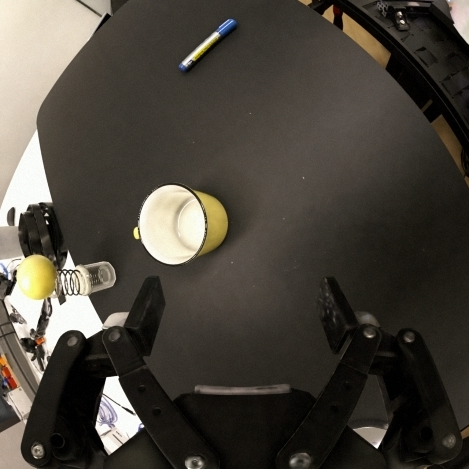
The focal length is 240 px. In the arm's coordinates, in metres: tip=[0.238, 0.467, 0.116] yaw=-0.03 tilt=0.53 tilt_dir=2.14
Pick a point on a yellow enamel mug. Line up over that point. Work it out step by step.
Yellow enamel mug: at (176, 239)
Where the gripper would land: (281, 243)
Gap right in the image ≈ -0.146 m
Gap up in the image ≈ 0.002 m
Image right, in the arm's axes = (cos(yaw), sin(yaw)) = (cos(-0.03), sin(-0.03)) = (1.000, -0.030)
Image up, in the arm's axes = (-sin(yaw), cos(yaw)) = (0.030, 1.000)
Move = gap right × image right + gap up × image up = -0.146 × (1.000, -0.030) + 0.002 × (0.030, 1.000) = (-0.146, 0.006) m
Target = tip + move = (0.238, 0.467) + (-0.146, 0.006) = (0.092, 0.473) m
Length of the move = √((-0.146)² + 0.006²) = 0.146 m
Lined up to begin with (within 0.02 m)? 0.146 ≥ 0.02, so no
